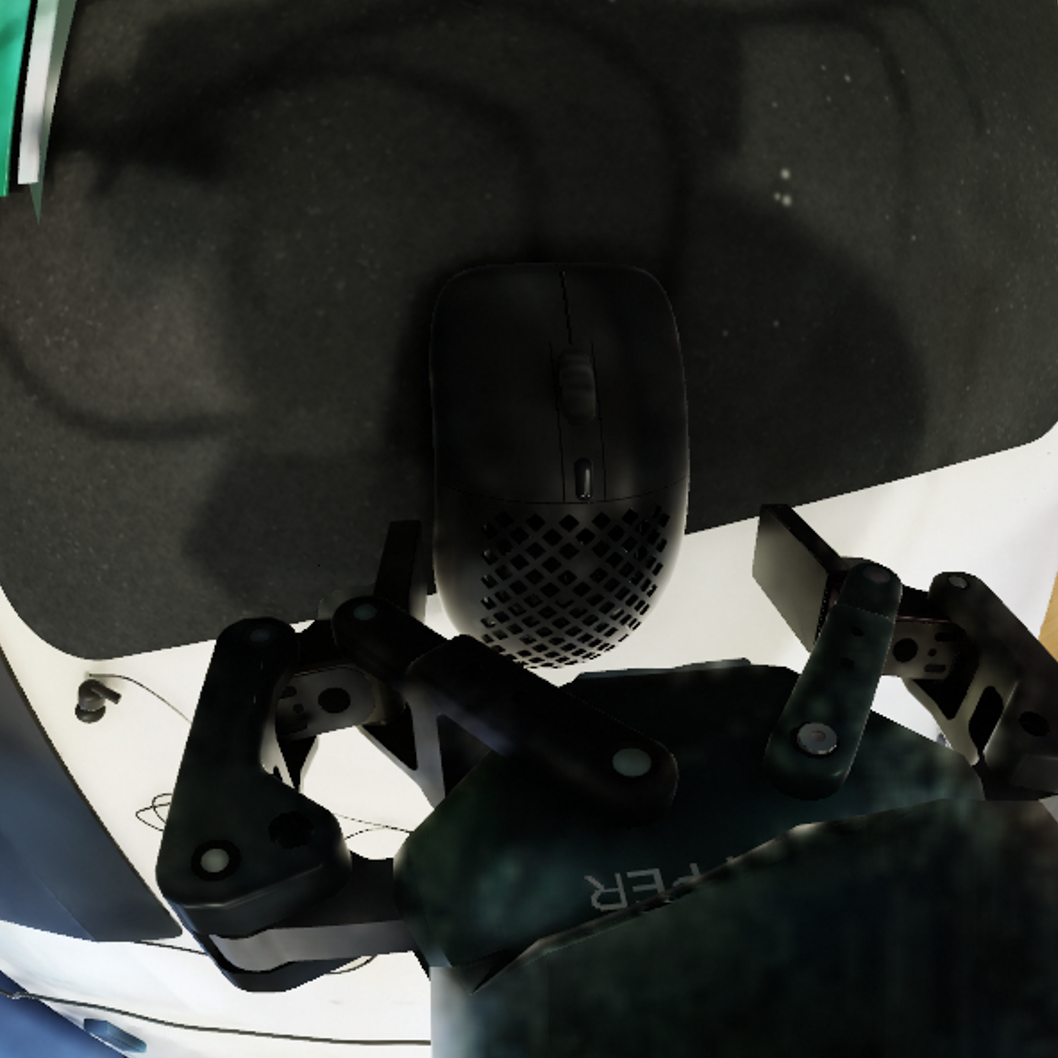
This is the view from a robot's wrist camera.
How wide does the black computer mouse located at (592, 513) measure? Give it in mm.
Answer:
61 millimetres
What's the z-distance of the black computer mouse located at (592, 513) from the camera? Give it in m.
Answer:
0.142 metres
